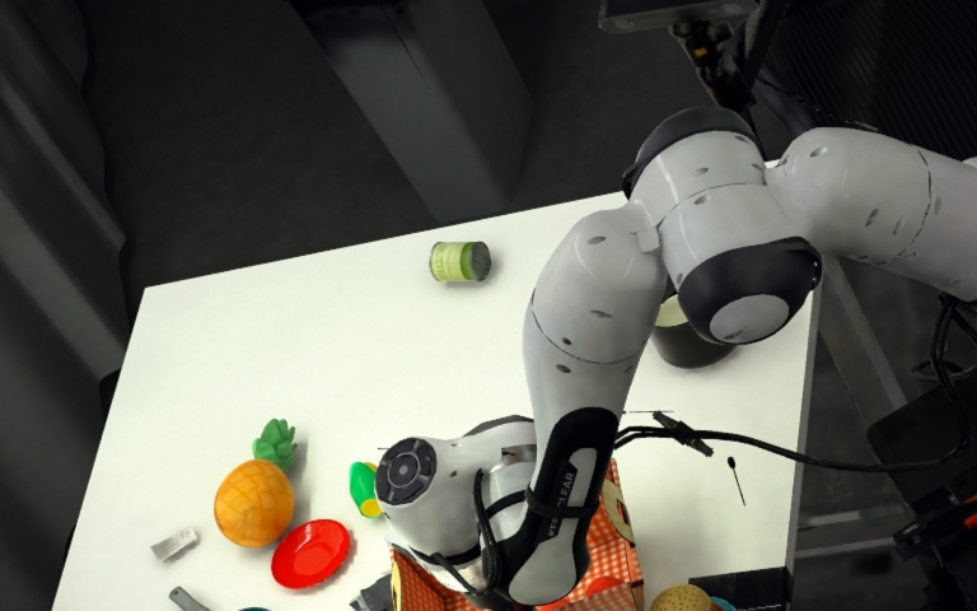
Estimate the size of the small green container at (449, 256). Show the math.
Actual size ~ 7.3 cm
Edge pixels: (429, 261), (490, 261)
Apparent size = 490 - 429 = 61 px
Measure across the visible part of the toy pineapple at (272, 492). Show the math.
Actual size ~ 7.8 cm
Edge pixels: (238, 466), (293, 507)
Apparent size = sqrt((293 - 238)**2 + (507 - 466)**2) = 69 px
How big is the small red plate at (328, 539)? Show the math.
Actual size ~ 9.7 cm
Edge pixels: (279, 584), (340, 523)
Apparent size = sqrt((340 - 279)**2 + (584 - 523)**2) = 86 px
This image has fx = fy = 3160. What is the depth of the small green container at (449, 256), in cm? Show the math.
Depth = focal length * actual size / apparent size = 3160 * 7.3 / 61 = 378.2 cm
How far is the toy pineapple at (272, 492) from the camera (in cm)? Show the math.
Depth = focal length * actual size / apparent size = 3160 * 7.8 / 69 = 357.2 cm
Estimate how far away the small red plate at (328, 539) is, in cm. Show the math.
Depth = focal length * actual size / apparent size = 3160 * 9.7 / 86 = 356.4 cm
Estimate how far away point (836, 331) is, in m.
3.70
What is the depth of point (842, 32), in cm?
430.2
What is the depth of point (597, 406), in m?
2.77
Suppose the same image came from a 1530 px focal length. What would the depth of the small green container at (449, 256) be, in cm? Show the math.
Depth = focal length * actual size / apparent size = 1530 * 7.3 / 61 = 183.1 cm
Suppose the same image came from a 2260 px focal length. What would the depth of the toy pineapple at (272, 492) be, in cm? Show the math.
Depth = focal length * actual size / apparent size = 2260 * 7.8 / 69 = 255.5 cm
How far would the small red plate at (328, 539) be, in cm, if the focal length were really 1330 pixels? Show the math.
Depth = focal length * actual size / apparent size = 1330 * 9.7 / 86 = 150.0 cm
